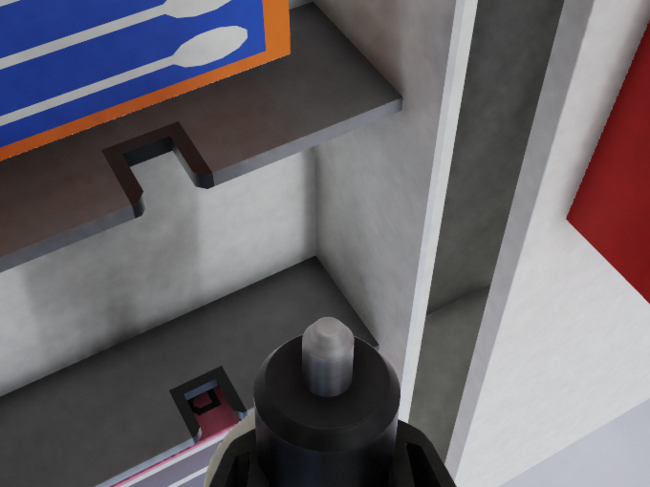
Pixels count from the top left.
depth at pixel [531, 155] = 6 inches
range to pixel [348, 79] = 7 inches
the black cylinder at [346, 444] depth value = 5 inches
distant one of pixel [158, 248], pixel [424, 79] = pixel [158, 248]
pixel [593, 32] depth value = 5 inches
